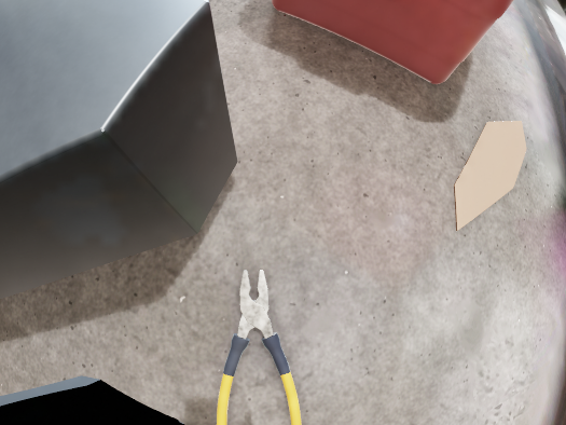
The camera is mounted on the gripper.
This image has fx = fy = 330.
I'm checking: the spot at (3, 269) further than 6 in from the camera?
Yes.

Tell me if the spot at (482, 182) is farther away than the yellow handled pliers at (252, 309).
Yes.

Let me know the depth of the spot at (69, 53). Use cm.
Approximately 13.2 cm.

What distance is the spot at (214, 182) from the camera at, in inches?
Approximately 11.7 in.

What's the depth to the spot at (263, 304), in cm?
Approximately 32.5 cm.

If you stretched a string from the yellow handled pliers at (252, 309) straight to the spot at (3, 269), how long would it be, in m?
Approximately 0.243 m.

